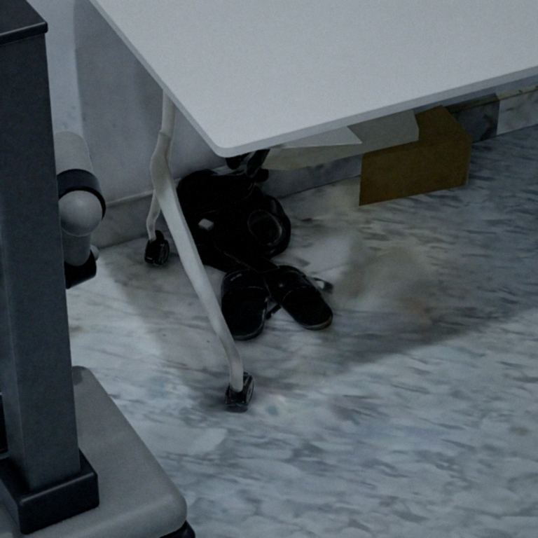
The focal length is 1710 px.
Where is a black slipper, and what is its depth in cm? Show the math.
Location: (249, 307)
Edge pixels: (221, 304), (268, 302)
Span in the image = √((268 − 221)² + (304 − 302)²) = 47 px
Real span ≈ 10.8 cm
Depth = focal length × real span / span in the image = 1710 × 10.8 / 47 = 392.9 cm
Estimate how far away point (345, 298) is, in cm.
397.7
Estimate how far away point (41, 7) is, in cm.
368.8
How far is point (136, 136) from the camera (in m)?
4.006
